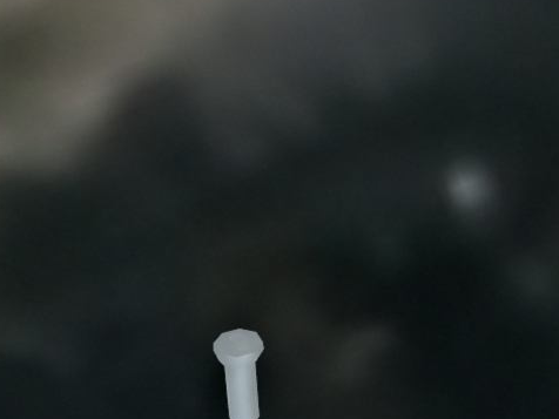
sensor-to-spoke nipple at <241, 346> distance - 102 millimetres
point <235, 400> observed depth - 106 millimetres
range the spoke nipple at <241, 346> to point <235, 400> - 8 millimetres
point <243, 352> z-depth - 102 millimetres
